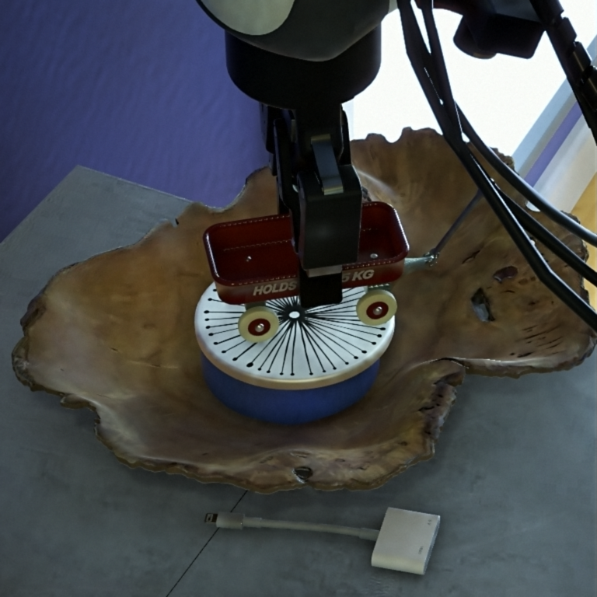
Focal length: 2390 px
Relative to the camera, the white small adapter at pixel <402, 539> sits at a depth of 117.1 cm.
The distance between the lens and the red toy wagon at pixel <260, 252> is 122.8 cm.
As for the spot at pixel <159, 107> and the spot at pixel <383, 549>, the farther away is the spot at pixel <159, 107>.
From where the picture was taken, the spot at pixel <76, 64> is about 146.2 cm away.
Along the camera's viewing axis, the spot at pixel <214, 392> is 124.3 cm out.
